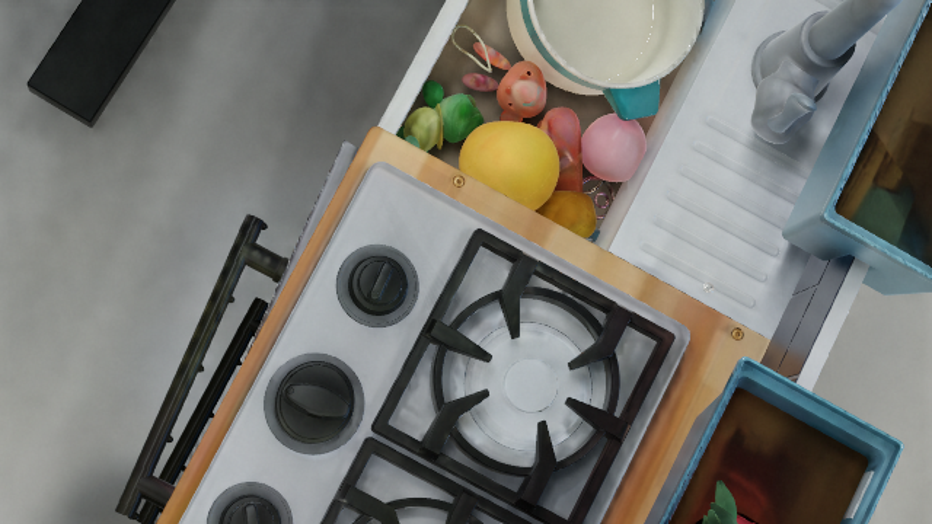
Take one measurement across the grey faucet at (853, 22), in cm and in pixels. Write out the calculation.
Actual size ~ 2.3 cm
Edges: (838, 4), (864, 34)
Apparent size = sqrt((864 - 838)**2 + (34 - 4)**2) = 40 px
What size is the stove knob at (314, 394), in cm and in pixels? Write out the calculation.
Actual size ~ 4.8 cm
Edges: (314, 360), (314, 443)
Apparent size = 443 - 360 = 83 px
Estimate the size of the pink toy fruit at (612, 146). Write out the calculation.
Actual size ~ 4.3 cm
Edges: (597, 177), (625, 121)
Apparent size = sqrt((625 - 597)**2 + (177 - 121)**2) = 63 px
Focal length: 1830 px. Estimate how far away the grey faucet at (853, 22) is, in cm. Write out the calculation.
Distance = focal length * actual size / apparent size = 1830 * 2.3 / 40 = 105.2 cm
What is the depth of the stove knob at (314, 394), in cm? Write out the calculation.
Distance = focal length * actual size / apparent size = 1830 * 4.8 / 83 = 105.8 cm
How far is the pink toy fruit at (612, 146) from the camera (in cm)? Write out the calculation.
Distance = focal length * actual size / apparent size = 1830 * 4.3 / 63 = 124.9 cm
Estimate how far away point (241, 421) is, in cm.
106.4
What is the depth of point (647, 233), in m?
1.134
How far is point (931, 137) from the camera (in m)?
1.017
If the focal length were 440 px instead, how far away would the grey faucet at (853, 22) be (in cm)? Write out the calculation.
Distance = focal length * actual size / apparent size = 440 * 2.3 / 40 = 25.3 cm
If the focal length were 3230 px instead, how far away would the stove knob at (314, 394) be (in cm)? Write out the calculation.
Distance = focal length * actual size / apparent size = 3230 * 4.8 / 83 = 186.8 cm
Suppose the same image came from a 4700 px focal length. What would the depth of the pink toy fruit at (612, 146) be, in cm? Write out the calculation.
Distance = focal length * actual size / apparent size = 4700 * 4.3 / 63 = 320.8 cm
